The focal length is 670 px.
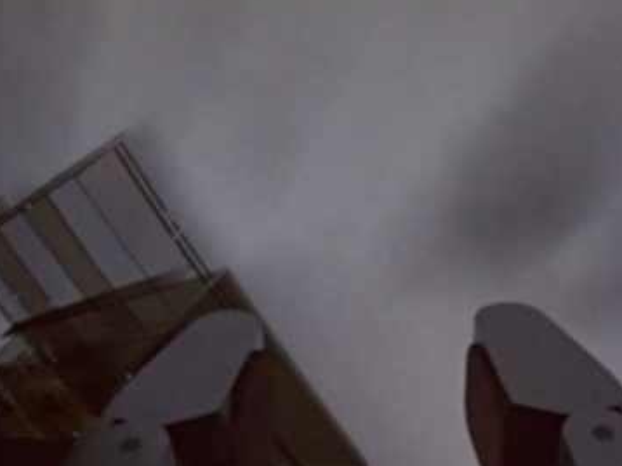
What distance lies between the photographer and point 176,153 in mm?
261

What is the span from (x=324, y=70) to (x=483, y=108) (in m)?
0.05

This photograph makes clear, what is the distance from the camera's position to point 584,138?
17.7cm

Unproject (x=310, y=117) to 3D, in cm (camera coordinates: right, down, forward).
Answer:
(-0.1, -3.9, 22.0)

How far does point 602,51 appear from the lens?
160 mm

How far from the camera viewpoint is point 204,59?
0.745 feet

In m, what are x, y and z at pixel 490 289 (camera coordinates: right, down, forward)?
(0.062, 0.019, 0.225)

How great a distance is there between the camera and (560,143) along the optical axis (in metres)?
0.18

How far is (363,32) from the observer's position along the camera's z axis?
7.58 inches

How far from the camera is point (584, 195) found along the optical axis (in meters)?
0.19

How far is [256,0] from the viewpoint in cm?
20.3

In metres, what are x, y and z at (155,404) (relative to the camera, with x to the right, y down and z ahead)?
(-0.037, 0.039, 0.150)

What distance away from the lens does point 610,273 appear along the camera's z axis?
0.20 m
